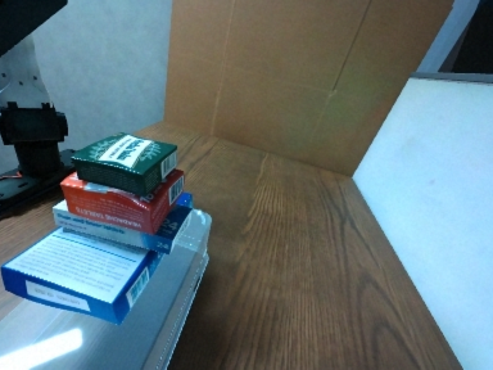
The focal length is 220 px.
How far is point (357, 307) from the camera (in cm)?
36.6
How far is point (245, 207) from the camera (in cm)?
53.6
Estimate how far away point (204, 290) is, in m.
0.331
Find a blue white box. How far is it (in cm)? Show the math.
Location: (39, 271)
Opposite edges: (18, 255), (143, 289)
Span in the image = √((143 − 18)² + (289 − 255)²) = 130 px
True span ≈ 10.8 cm
Distance = focal length × true span / span in the image = 220 × 10.8 / 130 = 18.3 cm
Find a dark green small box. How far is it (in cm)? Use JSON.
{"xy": [147, 165], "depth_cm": 17.9}
